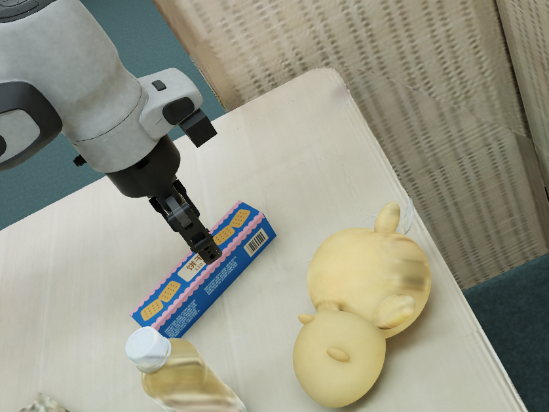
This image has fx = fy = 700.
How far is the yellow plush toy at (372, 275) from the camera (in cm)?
72.0
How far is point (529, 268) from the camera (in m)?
1.623
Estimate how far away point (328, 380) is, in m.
0.677
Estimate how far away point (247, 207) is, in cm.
93.9
